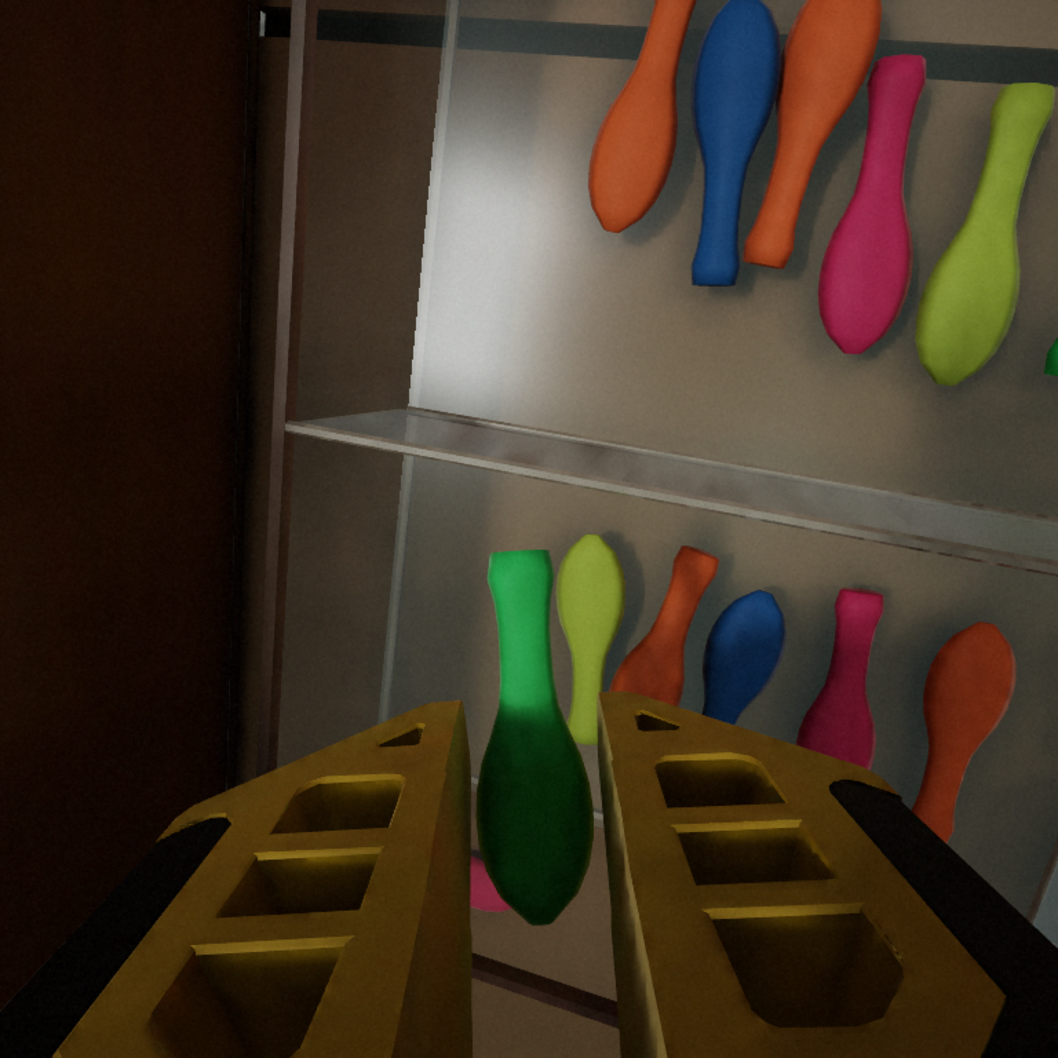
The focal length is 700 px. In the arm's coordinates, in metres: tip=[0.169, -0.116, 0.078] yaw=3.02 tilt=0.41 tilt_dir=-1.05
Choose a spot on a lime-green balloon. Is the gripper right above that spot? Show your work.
Lime-green balloon: at (584, 576)
Where the gripper would land: (595, 594)
Gap right in the image ≈ -0.002 m
Gap up in the image ≈ 0.004 m
Image right, in the arm's axes = (cos(yaw), sin(yaw)) = (cos(3.02), sin(3.02)) = (-0.993, 0.121)
Image up, in the arm's axes = (-sin(yaw), cos(yaw)) = (-0.121, -0.993)
Move = gap right × image right + gap up × image up = -0.002 × (-0.993, 0.121) + 0.004 × (-0.121, -0.993) = (0.002, -0.004) m
New position = tip + move = (0.169, -0.116) + (0.002, -0.004) = (0.171, -0.120) m
Length of the move = √(0.002² + (-0.004)²) = 0.004 m
Lined up (within 0.02 m)? 0.004 < 0.02, so yes
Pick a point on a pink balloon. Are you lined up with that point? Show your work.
Pink balloon: at (827, 719)
Where the gripper would land: (595, 594)
Gap right in the image ≈ 0.046 m
Gap up in the image ≈ -0.026 m
Image right, in the arm's axes = (cos(yaw), sin(yaw)) = (cos(3.02), sin(3.02)) = (-0.993, 0.121)
Image up, in the arm's axes = (-sin(yaw), cos(yaw)) = (-0.121, -0.993)
Move = gap right × image right + gap up × image up = 0.046 × (-0.993, 0.121) + (-0.026) × (-0.121, -0.993) = (-0.043, 0.031) m
New position = tip + move = (0.169, -0.116) + (-0.043, 0.031) = (0.126, -0.085) m
Length of the move = √((-0.043)² + 0.031²) = 0.053 m
Lined up (within 0.02 m)? 0.053 ≥ 0.02, so no
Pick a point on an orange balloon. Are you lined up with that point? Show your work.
Orange balloon: at (838, 29)
Where the gripper would land: (595, 594)
Gap right in the image ≈ 0.044 m
Gap up in the image ≈ 0.100 m
Image right, in the arm's axes = (cos(yaw), sin(yaw)) = (cos(3.02), sin(3.02)) = (-0.993, 0.121)
Image up, in the arm's axes = (-sin(yaw), cos(yaw)) = (-0.121, -0.993)
Move = gap right × image right + gap up × image up = 0.044 × (-0.993, 0.121) + 0.100 × (-0.121, -0.993) = (-0.056, -0.094) m
New position = tip + move = (0.169, -0.116) + (-0.056, -0.094) = (0.113, -0.210) m
Length of the move = √((-0.056)² + (-0.094)²) = 0.109 m
Lined up (within 0.02 m)? 0.109 ≥ 0.02, so no
